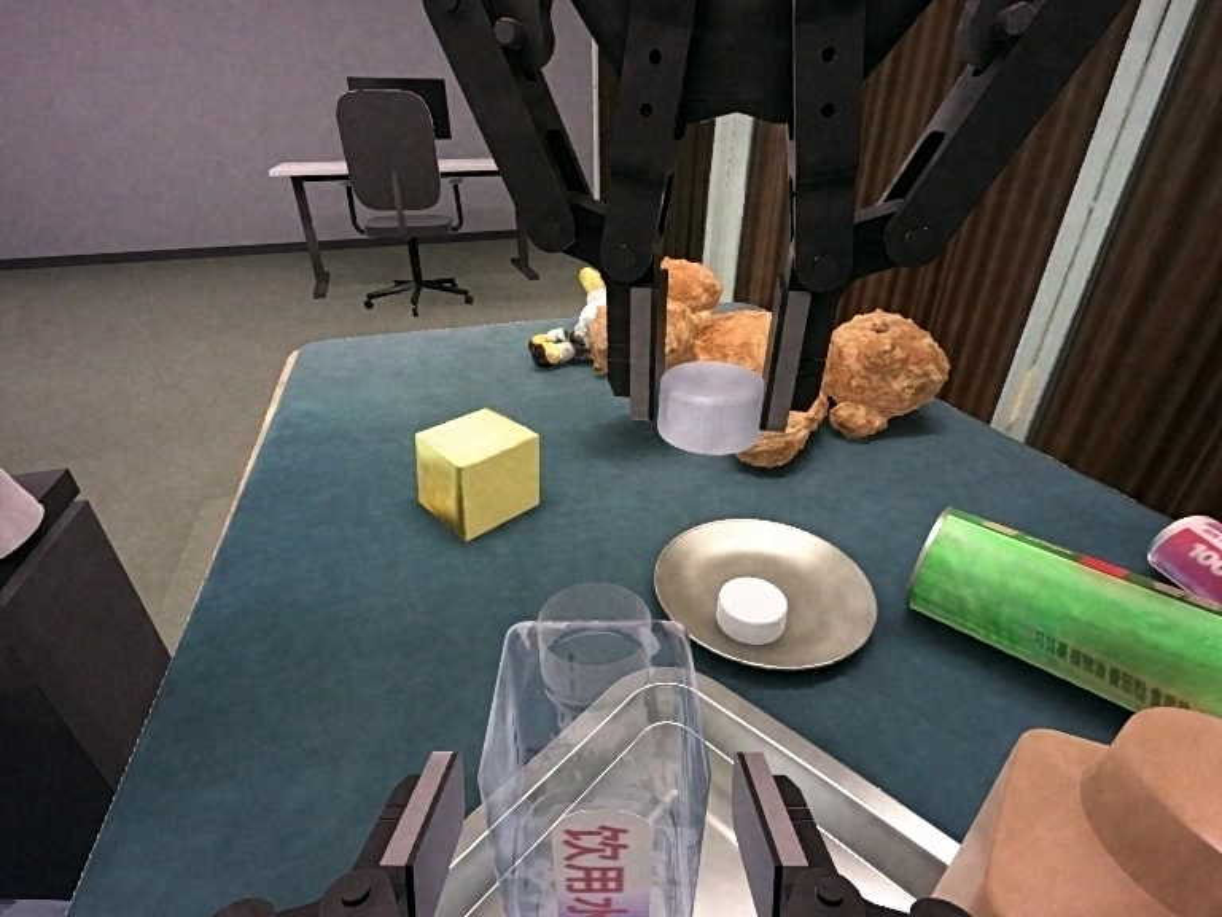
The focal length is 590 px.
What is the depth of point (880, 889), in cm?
23.0
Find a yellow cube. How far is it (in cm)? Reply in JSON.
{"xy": [452, 462], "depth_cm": 40.1}
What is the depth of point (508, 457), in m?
0.421
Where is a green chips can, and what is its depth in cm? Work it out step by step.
Position in the image: (1113, 632)
Endpoints: (1056, 674), (1097, 560)
Apparent span = √((1097 - 1056)² + (674 - 560)²) = 121 px
True span ≈ 6.2 cm
Depth = focal length · true span / apparent span = 590 · 6.2 / 121 = 30.2 cm
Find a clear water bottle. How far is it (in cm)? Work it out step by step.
Position in the image: (603, 704)
Endpoints: (483, 749), (706, 749)
Apparent span = 706 - 483 = 223 px
True span ≈ 4.6 cm
Depth = focal length · true span / apparent span = 590 · 4.6 / 223 = 12.2 cm
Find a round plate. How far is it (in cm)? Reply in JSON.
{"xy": [759, 550], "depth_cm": 40.9}
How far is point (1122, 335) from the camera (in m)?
0.566
